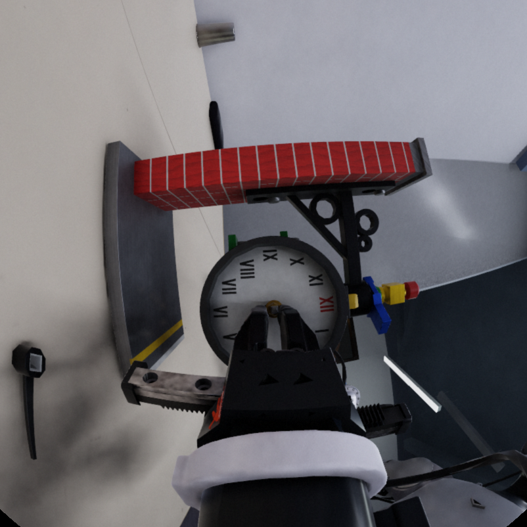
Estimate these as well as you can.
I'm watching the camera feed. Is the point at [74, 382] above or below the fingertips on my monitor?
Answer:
below
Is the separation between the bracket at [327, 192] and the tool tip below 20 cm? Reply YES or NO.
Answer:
YES
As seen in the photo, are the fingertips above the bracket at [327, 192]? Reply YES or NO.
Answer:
NO
